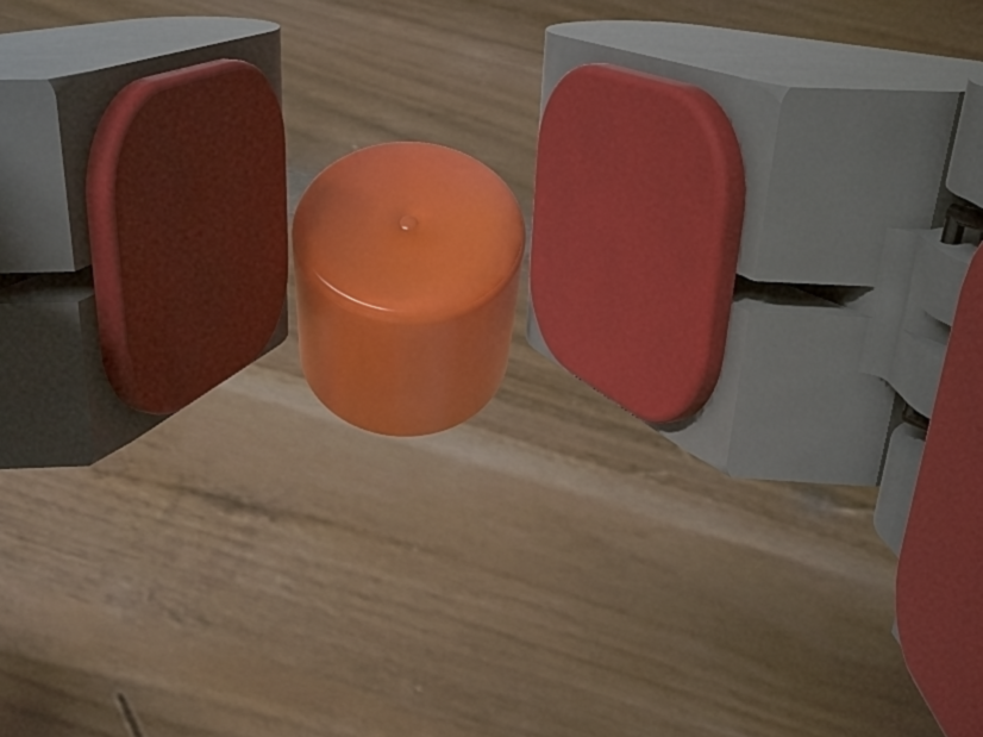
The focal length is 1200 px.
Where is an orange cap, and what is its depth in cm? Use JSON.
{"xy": [431, 335], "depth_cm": 13.3}
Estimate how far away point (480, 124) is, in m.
0.44
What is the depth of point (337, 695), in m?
0.34
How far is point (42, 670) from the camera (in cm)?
34.4
